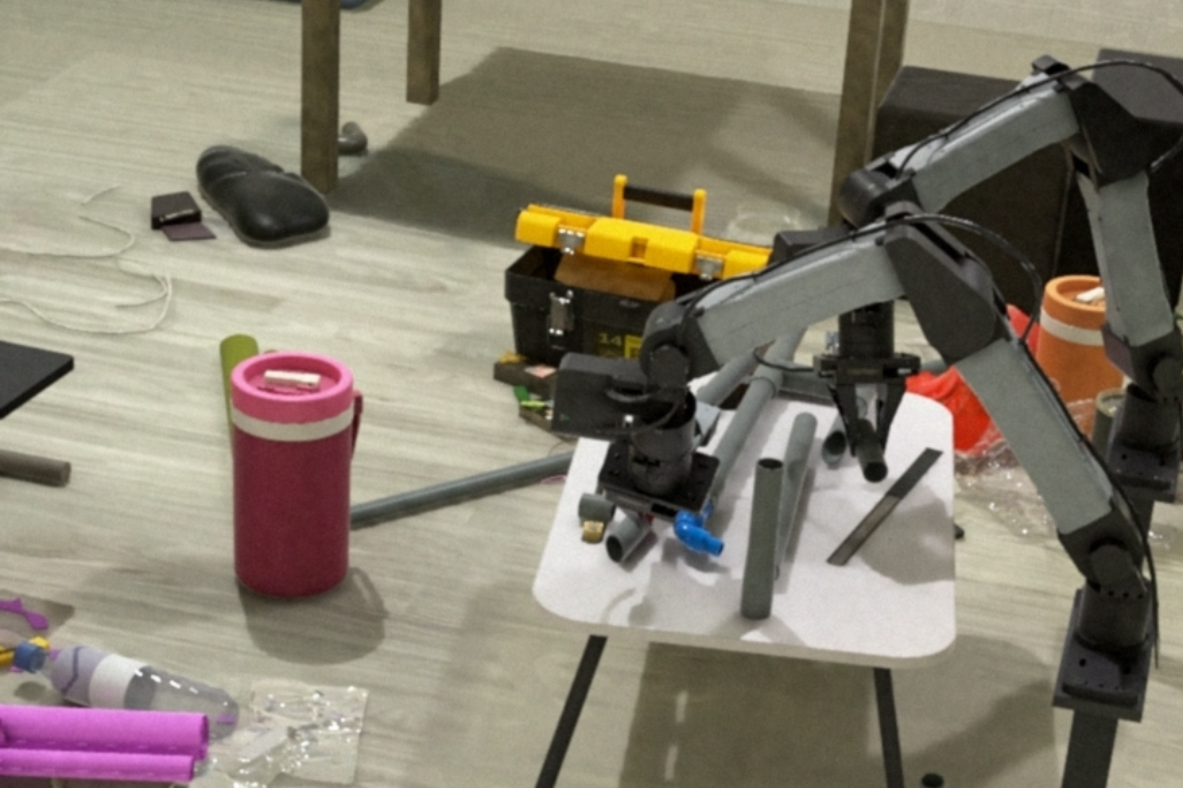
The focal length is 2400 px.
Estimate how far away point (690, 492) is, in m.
2.217
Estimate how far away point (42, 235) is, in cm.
361.4
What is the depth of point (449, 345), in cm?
335.9
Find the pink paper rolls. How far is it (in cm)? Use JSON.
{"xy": [59, 734], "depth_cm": 231.1}
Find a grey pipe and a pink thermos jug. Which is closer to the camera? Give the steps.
Grey pipe: pixel (763, 507), depth: about 217.1 cm
Pink thermos jug: pixel (311, 509), depth: about 263.7 cm
Depths: 217.1 < 263.7
Answer: grey pipe
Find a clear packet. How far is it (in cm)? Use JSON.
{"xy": [225, 781], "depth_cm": 233.7}
